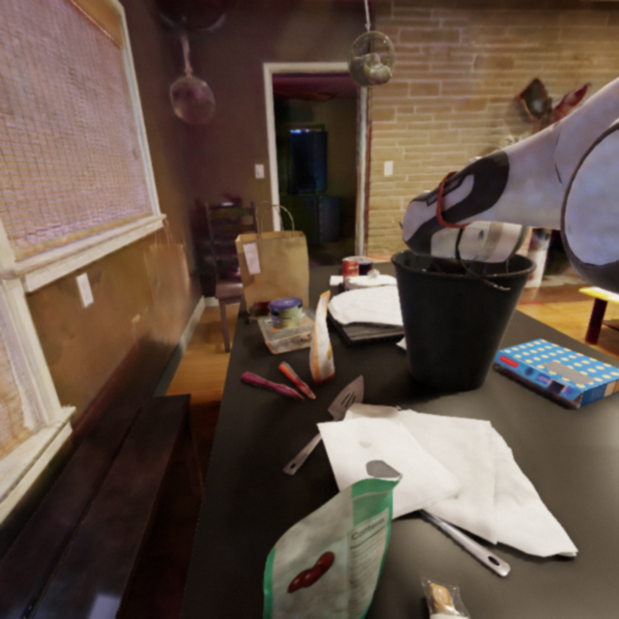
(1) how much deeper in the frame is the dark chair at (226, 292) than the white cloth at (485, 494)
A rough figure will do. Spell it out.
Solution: two hundred five centimetres
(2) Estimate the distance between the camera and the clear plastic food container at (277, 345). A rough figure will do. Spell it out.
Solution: ninety-four centimetres
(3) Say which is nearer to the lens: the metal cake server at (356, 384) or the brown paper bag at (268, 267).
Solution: the metal cake server
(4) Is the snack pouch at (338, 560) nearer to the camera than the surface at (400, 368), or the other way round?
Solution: the snack pouch at (338, 560)
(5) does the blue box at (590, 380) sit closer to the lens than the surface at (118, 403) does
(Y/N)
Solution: Y
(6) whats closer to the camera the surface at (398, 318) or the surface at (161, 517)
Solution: the surface at (398, 318)
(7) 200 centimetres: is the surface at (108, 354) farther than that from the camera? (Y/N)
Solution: N
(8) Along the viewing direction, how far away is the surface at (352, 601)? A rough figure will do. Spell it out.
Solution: thirty-four centimetres
